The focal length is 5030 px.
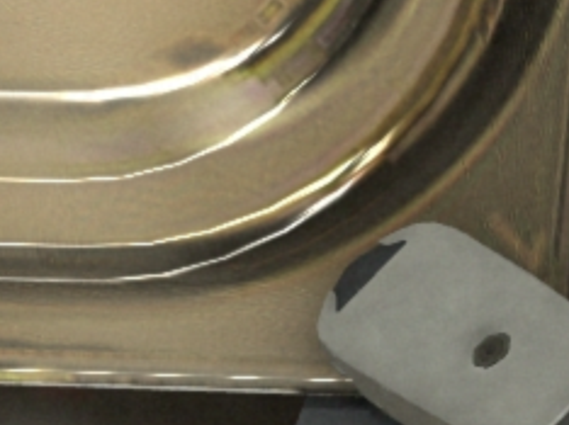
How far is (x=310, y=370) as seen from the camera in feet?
1.935

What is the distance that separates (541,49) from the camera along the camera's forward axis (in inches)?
23.65

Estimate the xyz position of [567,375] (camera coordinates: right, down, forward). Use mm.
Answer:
(31, 18, 556)

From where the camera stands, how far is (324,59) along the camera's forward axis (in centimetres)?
60.3

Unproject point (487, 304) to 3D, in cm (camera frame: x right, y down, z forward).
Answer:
(2.3, 1.0, 57.2)

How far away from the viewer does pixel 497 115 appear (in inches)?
23.56

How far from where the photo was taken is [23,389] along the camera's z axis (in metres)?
0.677

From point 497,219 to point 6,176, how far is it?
0.061 meters

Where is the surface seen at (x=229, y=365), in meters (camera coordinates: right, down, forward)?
(-0.006, 0.018, 0.592)

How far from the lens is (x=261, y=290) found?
1.956 ft

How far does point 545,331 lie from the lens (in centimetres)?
56.3

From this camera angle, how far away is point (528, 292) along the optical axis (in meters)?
0.570

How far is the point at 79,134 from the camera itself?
0.603m
